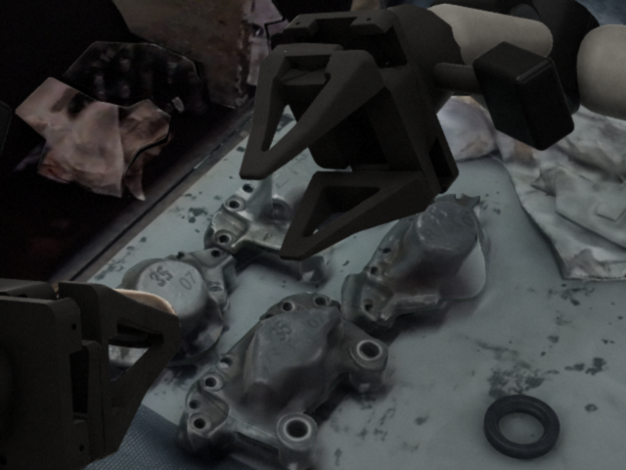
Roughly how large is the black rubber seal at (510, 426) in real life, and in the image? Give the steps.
Physical span ~ 4.5 cm
Edge pixels: (483, 426), (560, 426)
Span in the image = 560 - 483 = 77 px
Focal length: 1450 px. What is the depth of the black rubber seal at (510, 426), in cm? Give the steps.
Depth = focal length * physical span / span in the image = 1450 * 4.5 / 77 = 84.7 cm
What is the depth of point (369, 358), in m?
0.846
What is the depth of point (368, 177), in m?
0.735
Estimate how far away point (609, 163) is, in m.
1.000
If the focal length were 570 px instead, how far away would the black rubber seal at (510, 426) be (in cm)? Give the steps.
Depth = focal length * physical span / span in the image = 570 * 4.5 / 77 = 33.3 cm
